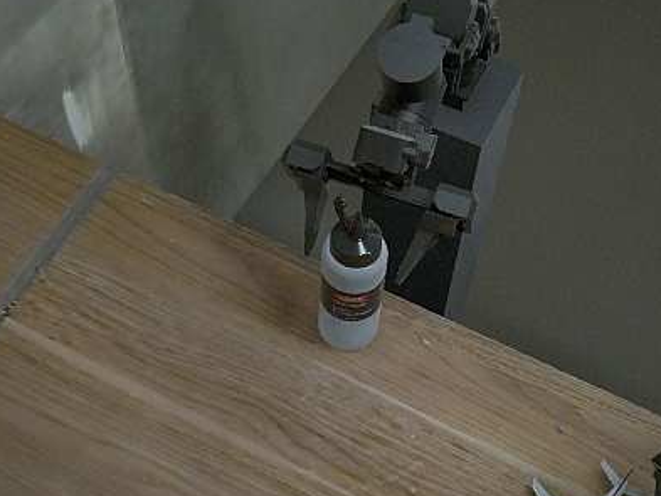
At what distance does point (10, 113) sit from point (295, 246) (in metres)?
0.925

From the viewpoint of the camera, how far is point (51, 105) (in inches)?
59.20

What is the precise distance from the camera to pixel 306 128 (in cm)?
244.6

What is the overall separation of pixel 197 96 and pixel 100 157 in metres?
0.272

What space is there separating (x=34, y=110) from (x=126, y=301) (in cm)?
41.5

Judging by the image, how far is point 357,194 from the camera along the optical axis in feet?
7.718

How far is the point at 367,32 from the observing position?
8.370 feet

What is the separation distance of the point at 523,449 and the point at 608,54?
1.683 m

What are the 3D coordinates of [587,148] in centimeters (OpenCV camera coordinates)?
(54.8, -21.2, 244.1)

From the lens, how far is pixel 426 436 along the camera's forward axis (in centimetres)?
110.7

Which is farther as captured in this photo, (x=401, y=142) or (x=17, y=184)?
(x=17, y=184)

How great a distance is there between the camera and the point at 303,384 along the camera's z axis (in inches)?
44.62

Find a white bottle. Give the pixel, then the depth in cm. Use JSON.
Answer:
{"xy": [355, 306], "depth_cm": 108.0}

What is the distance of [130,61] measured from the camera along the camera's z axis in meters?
1.644

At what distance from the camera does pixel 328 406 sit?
112.1 centimetres

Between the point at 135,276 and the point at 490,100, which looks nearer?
the point at 135,276

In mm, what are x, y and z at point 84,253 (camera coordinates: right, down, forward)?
(-261, 5, 1210)
